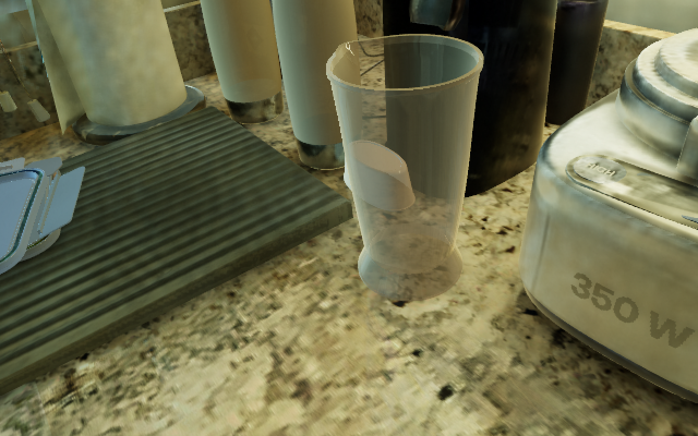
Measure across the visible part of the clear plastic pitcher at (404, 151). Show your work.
True size ≈ 20.3 cm
Opposite edges: (404, 34), (404, 300)
Apparent size = 300 - 34 = 266 px
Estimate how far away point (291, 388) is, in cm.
36.5
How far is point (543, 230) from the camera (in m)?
0.345
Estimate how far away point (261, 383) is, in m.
0.371
